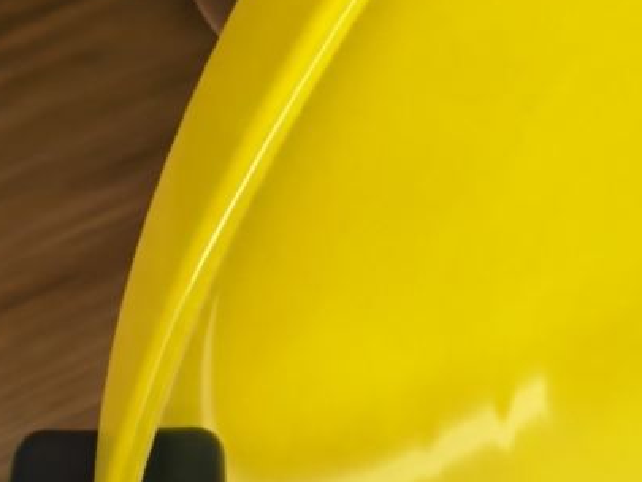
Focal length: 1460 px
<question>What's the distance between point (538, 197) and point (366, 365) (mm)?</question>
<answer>Just about 19 mm.</answer>
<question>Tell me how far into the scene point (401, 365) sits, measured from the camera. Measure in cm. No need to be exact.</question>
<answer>Maybe 12 cm.</answer>
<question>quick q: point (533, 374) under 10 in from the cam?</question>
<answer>yes</answer>
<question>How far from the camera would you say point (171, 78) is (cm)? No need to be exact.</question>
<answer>Point (171, 78) sits about 20 cm away.</answer>
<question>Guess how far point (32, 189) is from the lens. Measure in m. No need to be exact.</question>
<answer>Its depth is about 0.20 m.</answer>
